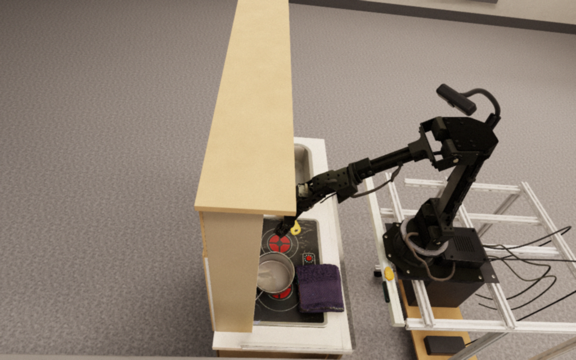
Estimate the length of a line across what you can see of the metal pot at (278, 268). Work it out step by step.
Actual span ≈ 9.7 cm
Edge pixels: (274, 295), (278, 252)
Apparent span = √((278 - 274)² + (295 - 252)²) = 43 px
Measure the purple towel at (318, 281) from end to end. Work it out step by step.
Actual span ≈ 10.9 cm
Edge pixels: (317, 264), (320, 312)
Apparent span = √((320 - 317)² + (312 - 264)²) = 48 px
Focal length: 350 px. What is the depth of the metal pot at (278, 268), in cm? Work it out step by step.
Distance = focal length · actual span / apparent span = 350 · 9.7 / 43 = 79.0 cm
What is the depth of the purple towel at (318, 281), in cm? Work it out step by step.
Distance = focal length · actual span / apparent span = 350 · 10.9 / 48 = 79.5 cm
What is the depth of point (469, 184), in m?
0.66
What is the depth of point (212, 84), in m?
2.42
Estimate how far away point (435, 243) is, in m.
0.76
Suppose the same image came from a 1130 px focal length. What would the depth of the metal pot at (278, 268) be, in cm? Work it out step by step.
Distance = focal length · actual span / apparent span = 1130 · 9.7 / 43 = 254.9 cm
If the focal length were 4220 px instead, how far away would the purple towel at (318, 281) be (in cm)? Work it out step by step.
Distance = focal length · actual span / apparent span = 4220 · 10.9 / 48 = 958.3 cm
